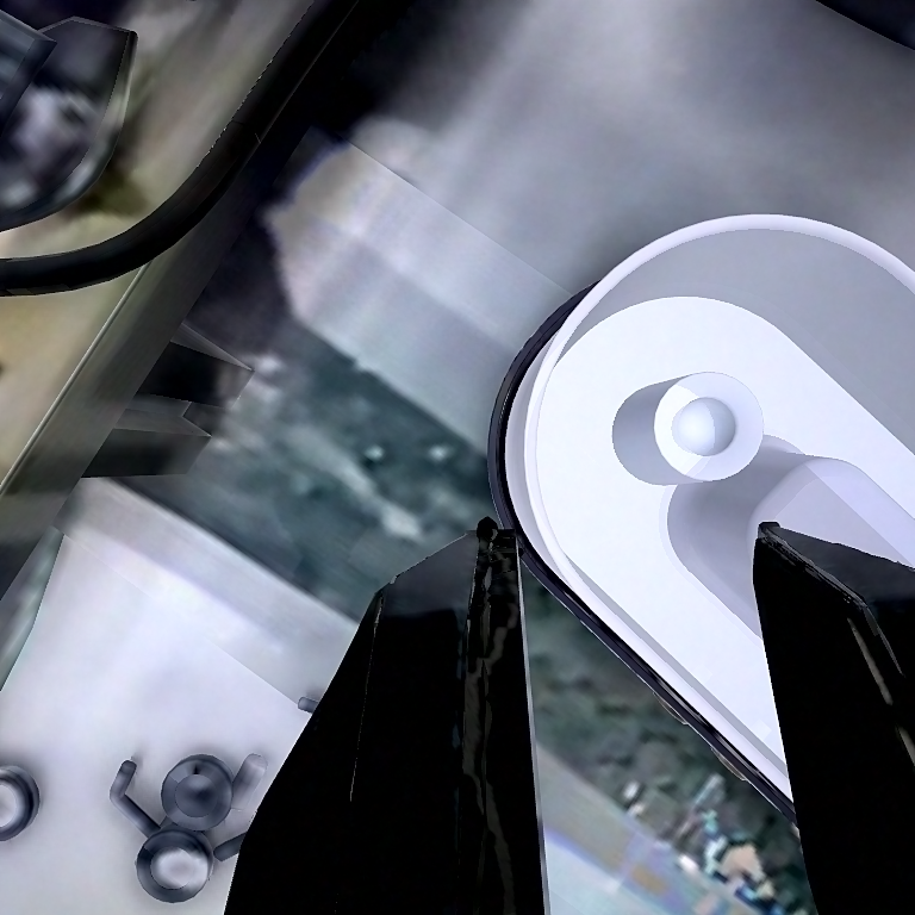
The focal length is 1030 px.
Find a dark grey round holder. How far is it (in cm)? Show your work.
Position in the image: (193, 807)
Edges: (161, 793), (254, 791)
Apparent span = √((254 − 161)² + (793 − 791)²) = 93 px
True span ≈ 2.3 cm
Distance from the camera = focal length × true span / apparent span = 1030 × 2.3 / 93 = 25.5 cm
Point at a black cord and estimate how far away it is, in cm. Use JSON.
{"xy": [78, 272], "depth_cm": 11.6}
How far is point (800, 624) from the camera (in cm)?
8.3
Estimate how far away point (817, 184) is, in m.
0.255
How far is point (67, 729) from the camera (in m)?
0.264
